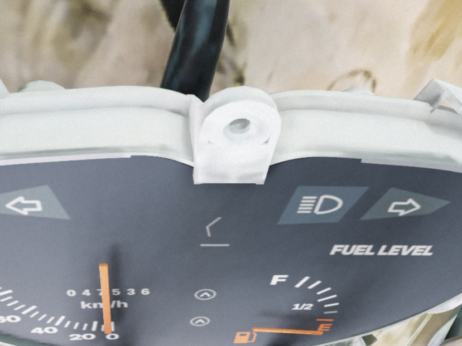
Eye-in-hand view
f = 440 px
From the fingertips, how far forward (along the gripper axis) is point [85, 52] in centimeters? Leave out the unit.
2.3

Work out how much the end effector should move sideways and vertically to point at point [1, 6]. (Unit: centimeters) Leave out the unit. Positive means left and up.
6.1, 12.9

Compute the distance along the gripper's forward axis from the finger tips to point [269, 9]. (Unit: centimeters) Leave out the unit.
4.1

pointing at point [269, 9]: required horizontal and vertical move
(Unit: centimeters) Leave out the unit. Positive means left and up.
-3.3, 13.1

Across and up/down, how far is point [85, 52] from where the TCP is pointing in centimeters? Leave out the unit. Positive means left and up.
3.8, 11.5

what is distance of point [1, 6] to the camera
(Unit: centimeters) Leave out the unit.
14.0

